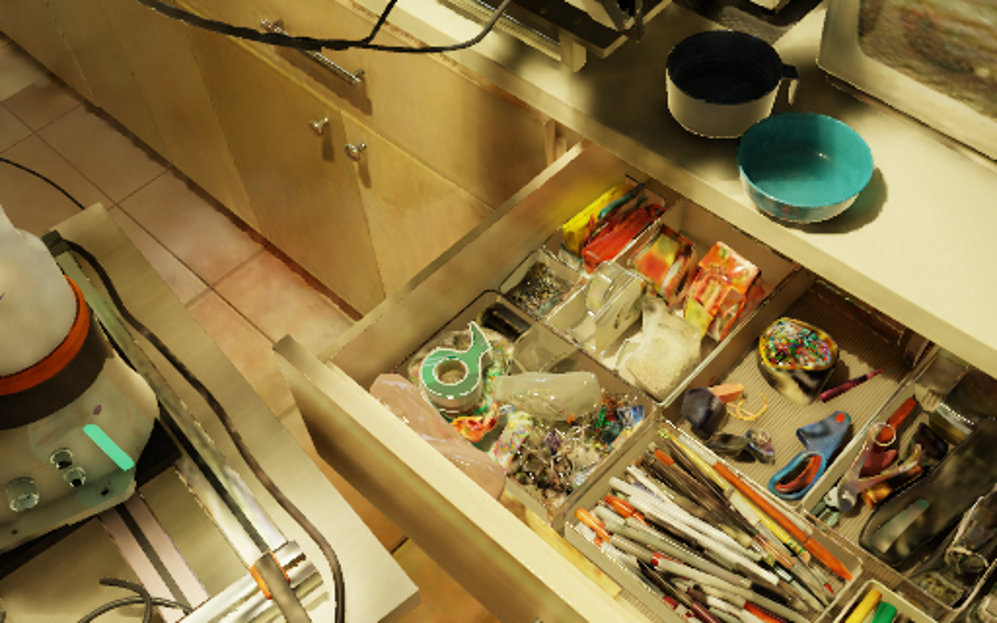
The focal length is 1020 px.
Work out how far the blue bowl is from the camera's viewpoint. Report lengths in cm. 93.4 centimeters
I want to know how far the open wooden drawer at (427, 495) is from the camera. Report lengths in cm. 85.5 centimeters
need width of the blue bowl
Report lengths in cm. 11.5 centimeters
